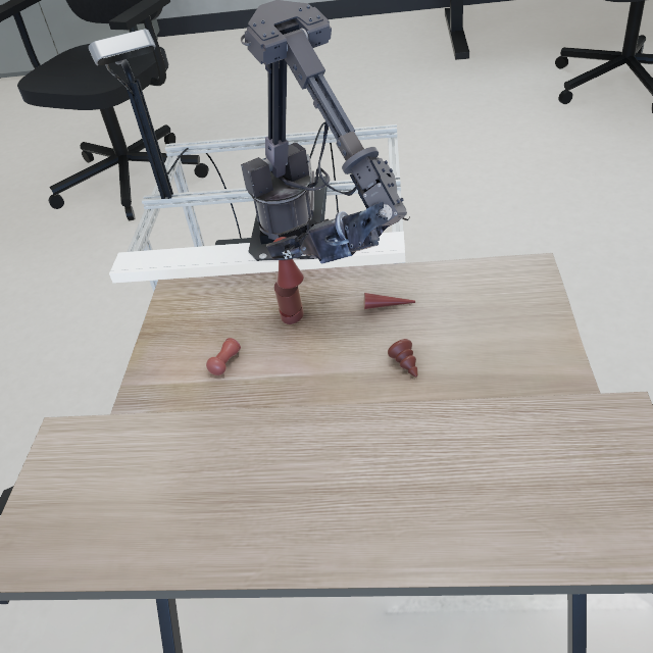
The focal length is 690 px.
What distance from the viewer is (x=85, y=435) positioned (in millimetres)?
729

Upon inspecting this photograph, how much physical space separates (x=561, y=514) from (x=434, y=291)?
0.486 metres

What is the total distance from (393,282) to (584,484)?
0.504 meters

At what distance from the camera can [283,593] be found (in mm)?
581

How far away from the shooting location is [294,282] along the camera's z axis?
95.7 centimetres

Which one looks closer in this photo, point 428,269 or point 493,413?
point 493,413

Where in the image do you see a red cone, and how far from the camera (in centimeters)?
(386, 300), 100.7 centimeters

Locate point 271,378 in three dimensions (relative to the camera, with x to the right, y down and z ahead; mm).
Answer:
(-74, 70, 937)

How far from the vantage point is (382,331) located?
0.980 m

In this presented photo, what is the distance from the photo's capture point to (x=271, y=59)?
2.841 feet

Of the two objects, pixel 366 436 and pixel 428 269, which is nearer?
pixel 366 436

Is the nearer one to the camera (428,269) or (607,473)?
(607,473)

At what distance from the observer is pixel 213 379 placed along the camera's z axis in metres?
0.948

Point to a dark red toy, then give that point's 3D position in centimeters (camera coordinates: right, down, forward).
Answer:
(402, 357), at (10.0, 4.1, 90.9)

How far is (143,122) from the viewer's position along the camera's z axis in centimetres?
123.9

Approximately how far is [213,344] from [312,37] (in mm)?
436

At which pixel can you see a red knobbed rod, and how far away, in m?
(232, 348), 0.961 m

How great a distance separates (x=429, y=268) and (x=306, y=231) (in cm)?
24.6

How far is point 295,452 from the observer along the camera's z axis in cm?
68.0

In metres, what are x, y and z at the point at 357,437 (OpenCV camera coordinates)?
(0.031, 0.110, 0.685)
